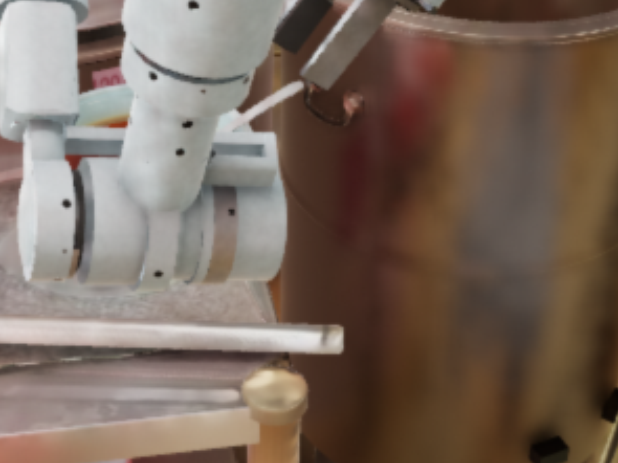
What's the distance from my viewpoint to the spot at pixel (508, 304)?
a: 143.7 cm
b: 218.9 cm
a
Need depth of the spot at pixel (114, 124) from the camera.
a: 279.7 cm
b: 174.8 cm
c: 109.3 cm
c
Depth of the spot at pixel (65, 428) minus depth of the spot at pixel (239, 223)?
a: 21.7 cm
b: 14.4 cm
b
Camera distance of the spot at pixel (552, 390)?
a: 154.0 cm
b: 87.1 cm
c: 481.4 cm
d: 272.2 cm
a
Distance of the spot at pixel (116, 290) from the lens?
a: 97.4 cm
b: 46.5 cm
a
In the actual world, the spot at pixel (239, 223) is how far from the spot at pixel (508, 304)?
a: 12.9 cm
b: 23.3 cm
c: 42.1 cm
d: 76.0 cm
d
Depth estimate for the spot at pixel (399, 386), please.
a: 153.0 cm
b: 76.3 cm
a
